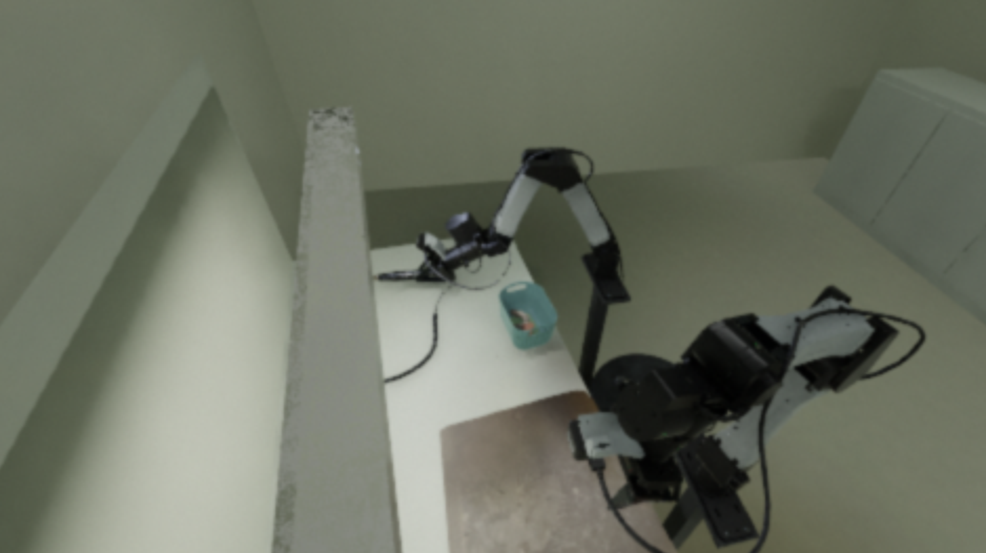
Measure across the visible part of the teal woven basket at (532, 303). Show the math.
Real size ≈ 12.9 cm
Edges: (504, 325), (550, 302)
Size in the image = √((550 − 504)² + (325 − 302)²) = 51 px
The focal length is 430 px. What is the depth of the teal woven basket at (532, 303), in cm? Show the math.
Depth = focal length × real size / size in the image = 430 × 12.9 / 51 = 108.8 cm
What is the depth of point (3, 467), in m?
0.336
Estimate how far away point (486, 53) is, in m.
2.566
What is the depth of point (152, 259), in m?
0.588
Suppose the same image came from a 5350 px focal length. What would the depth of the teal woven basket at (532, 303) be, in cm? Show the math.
Depth = focal length × real size / size in the image = 5350 × 12.9 / 51 = 1353.2 cm
